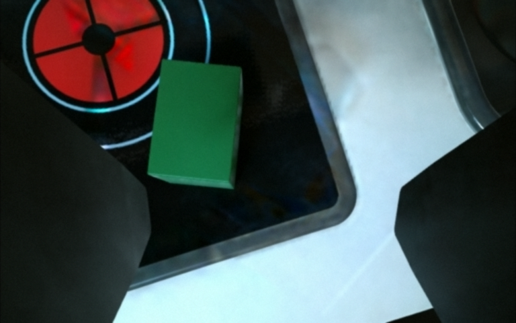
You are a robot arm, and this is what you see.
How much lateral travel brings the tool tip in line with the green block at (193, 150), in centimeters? left by 2.4 cm
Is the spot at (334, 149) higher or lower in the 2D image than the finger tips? higher
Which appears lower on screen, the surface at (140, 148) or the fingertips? the fingertips
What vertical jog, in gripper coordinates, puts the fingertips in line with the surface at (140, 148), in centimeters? down by 2.1 cm
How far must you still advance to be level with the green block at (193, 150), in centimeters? around 4.4 cm
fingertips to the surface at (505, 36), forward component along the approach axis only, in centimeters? around 16.3 cm
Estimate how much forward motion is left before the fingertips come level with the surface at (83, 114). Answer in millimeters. around 87 mm
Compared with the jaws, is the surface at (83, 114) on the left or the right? left
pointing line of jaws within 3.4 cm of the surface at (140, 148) no
